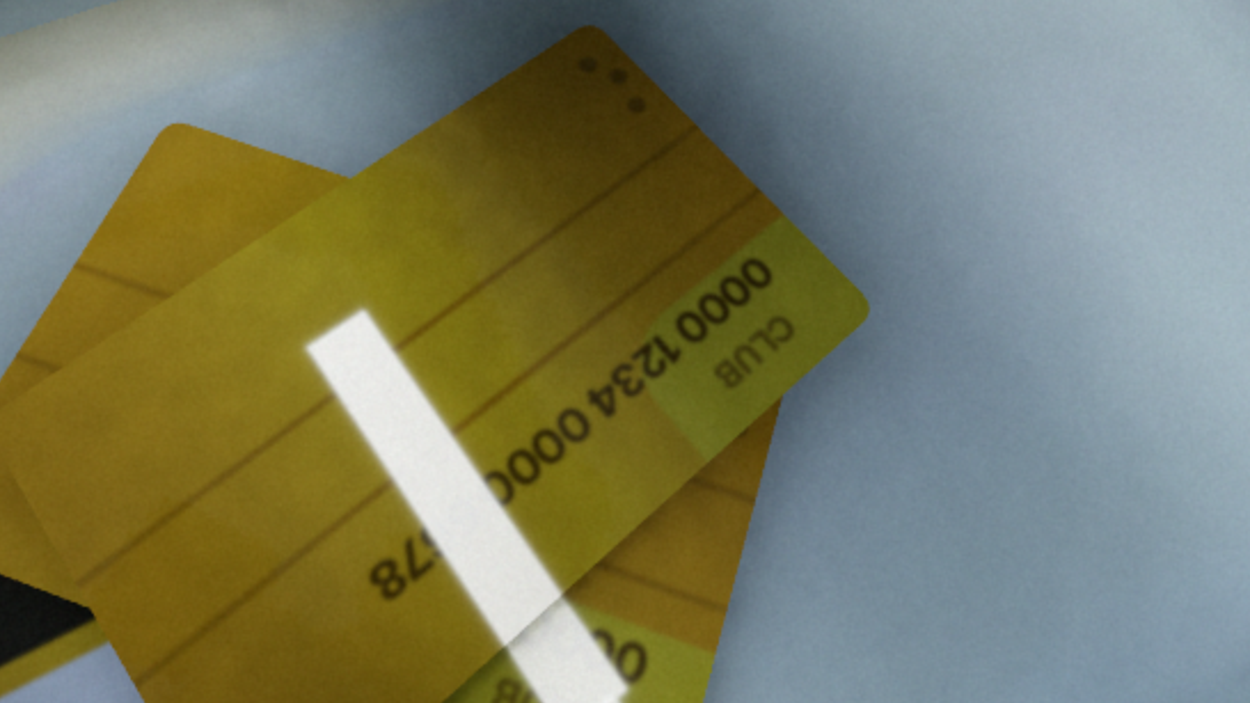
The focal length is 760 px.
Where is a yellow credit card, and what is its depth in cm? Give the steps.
Position in the image: (232, 534)
Edge pixels: (109, 644), (775, 205)
Apparent span = sqrt((775 - 109)**2 + (644 - 205)**2) = 798 px
Real span ~ 8.7 cm
Distance = focal length * real span / apparent span = 760 * 8.7 / 798 = 8.3 cm
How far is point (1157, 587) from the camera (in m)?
0.090
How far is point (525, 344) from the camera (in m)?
0.089
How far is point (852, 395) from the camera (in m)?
0.096
